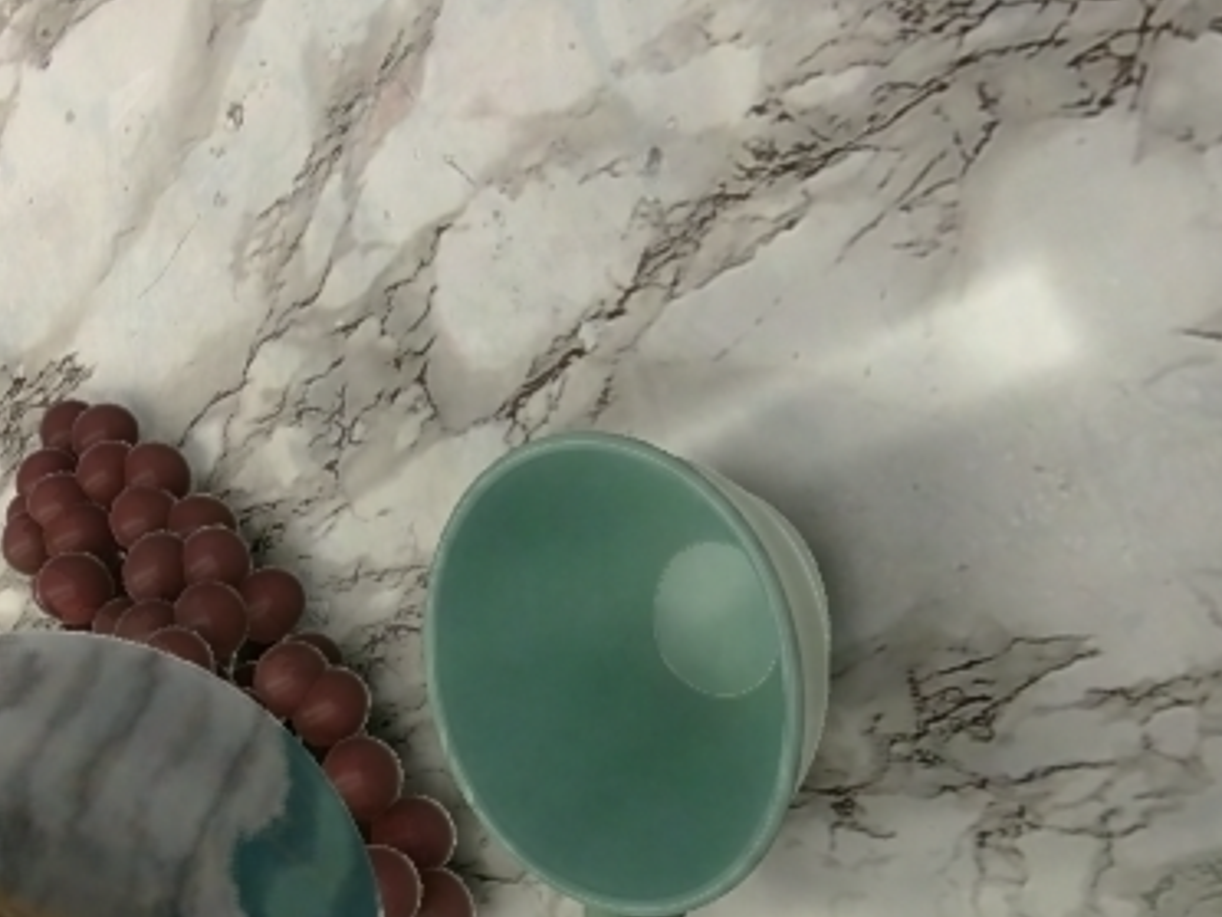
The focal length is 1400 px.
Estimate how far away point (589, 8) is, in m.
0.334
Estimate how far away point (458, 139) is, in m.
0.361
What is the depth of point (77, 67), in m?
0.447
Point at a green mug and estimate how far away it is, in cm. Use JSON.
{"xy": [704, 645], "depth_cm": 32.4}
